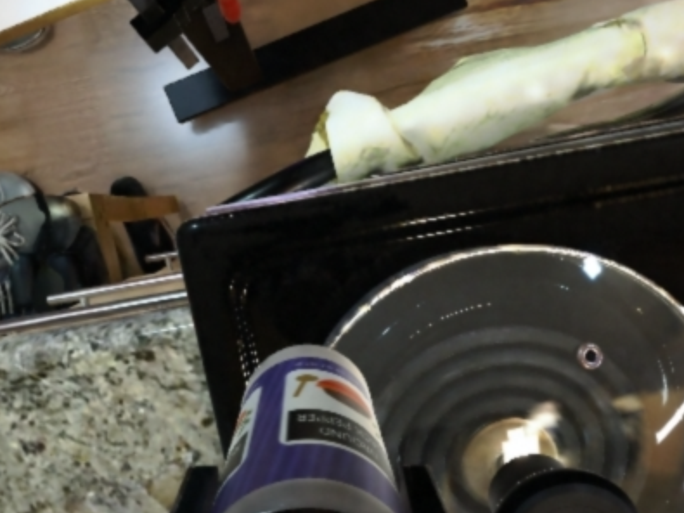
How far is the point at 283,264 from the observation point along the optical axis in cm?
23.0

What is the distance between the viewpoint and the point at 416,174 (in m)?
0.263

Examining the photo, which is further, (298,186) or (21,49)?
(21,49)

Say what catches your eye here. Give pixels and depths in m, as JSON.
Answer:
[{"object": "small spice jar", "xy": [293, 448], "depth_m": 0.102}, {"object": "towel", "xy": [596, 59], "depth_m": 0.283}]

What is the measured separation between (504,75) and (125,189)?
98.9 centimetres

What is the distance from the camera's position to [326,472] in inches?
3.68

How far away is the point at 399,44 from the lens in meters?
1.087

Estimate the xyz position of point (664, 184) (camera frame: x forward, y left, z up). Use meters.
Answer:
(0.234, -0.155, 0.035)

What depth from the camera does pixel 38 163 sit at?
1.063 m

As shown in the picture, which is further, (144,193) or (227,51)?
(144,193)

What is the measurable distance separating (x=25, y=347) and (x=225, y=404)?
0.156 m

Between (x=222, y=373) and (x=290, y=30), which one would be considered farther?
(x=290, y=30)

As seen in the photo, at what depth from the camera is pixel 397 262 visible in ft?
0.767

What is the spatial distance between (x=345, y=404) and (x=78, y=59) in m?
1.205

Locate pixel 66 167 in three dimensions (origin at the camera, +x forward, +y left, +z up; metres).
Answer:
(1.069, 0.664, 0.214)

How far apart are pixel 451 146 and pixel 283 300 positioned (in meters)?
0.149

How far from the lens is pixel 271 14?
105.6 cm

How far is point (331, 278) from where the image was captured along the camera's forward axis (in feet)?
0.763
